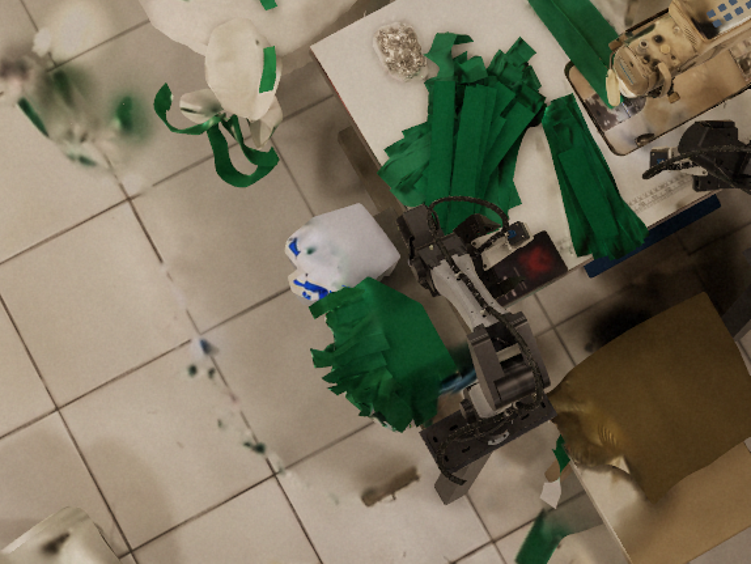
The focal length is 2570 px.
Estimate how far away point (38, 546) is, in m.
4.345
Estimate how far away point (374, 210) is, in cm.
502.1
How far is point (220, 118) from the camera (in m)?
4.521
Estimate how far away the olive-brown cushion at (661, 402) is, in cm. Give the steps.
True size ≈ 35.5 cm
Edge pixels: (574, 461), (739, 351)
Apparent size = √((739 - 574)² + (461 - 351)²) = 198 px
Depth = focal length × true size / apparent size = 2570 × 35.5 / 198 = 460.8 cm
